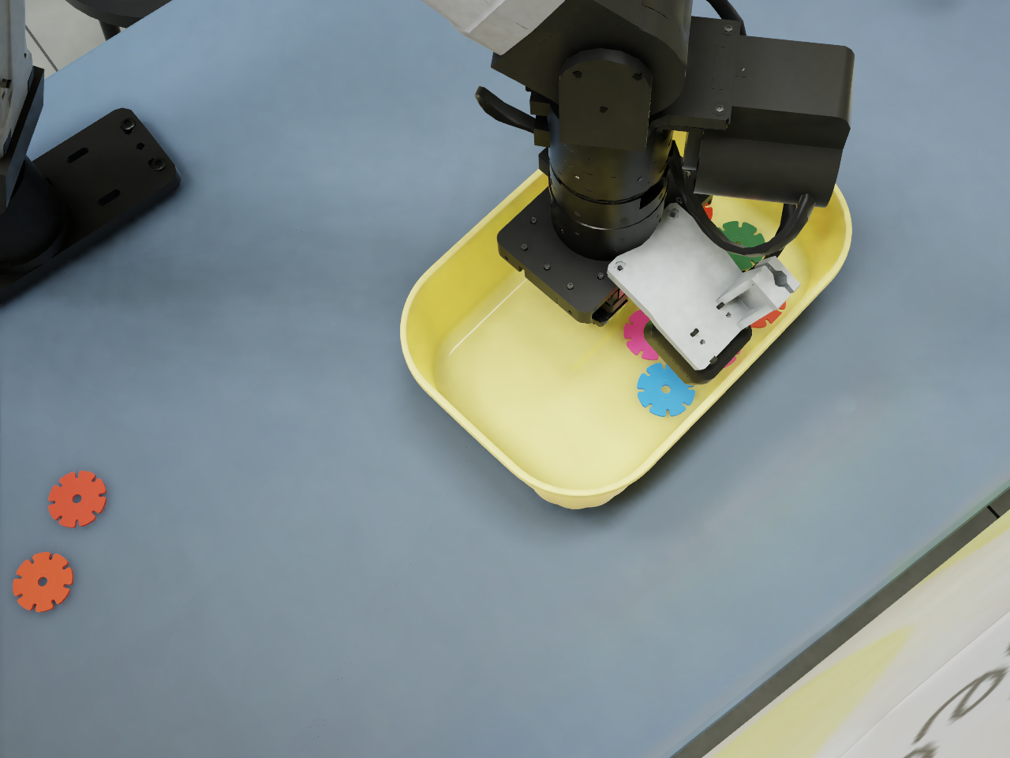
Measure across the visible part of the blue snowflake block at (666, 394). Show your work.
Physical size ≈ 3.3 cm
Opposite edges: (641, 374), (685, 409)
Size in pixels = √((685 − 641)² + (409 − 374)²) = 56 px
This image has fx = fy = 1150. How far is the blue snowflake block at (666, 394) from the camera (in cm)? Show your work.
Distance = focal length × physical size ÷ size in pixels = 1150 × 3.3 ÷ 56 = 67.8 cm
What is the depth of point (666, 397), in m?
0.656
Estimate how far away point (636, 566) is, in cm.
62.6
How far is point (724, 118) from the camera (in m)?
0.459
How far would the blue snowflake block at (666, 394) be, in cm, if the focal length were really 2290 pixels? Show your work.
Distance = focal length × physical size ÷ size in pixels = 2290 × 3.3 ÷ 56 = 134.9 cm
